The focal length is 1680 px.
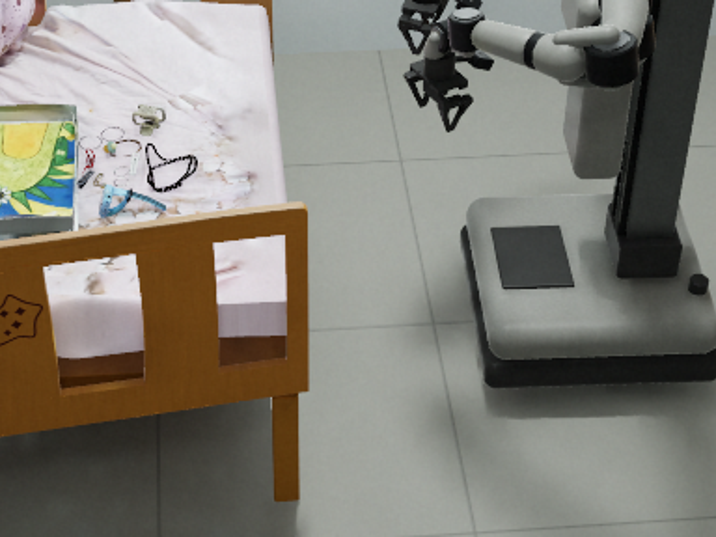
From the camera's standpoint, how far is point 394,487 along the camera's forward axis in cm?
328.6

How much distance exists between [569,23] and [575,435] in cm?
84.4

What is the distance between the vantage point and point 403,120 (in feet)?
13.93

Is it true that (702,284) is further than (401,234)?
No

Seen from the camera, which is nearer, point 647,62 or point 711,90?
point 647,62

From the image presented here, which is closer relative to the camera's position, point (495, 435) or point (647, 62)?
point (647, 62)

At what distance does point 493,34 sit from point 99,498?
1.19m

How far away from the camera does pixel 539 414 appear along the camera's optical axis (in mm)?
3446

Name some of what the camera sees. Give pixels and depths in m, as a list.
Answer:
- gray tray box (32, 114): 3.379 m
- blue watch (103, 204): 3.131 m

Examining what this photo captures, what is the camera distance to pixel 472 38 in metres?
2.87

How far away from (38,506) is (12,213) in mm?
569

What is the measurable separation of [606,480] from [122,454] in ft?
3.16

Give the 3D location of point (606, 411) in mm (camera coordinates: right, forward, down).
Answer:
(513, 3458, 294)

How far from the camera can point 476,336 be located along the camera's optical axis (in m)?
3.53

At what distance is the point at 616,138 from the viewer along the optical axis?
322.4cm

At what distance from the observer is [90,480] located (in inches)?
129.48

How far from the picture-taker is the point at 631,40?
107.13 inches

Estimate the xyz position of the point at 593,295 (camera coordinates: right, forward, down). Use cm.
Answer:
(48.1, 342.4, 5.5)
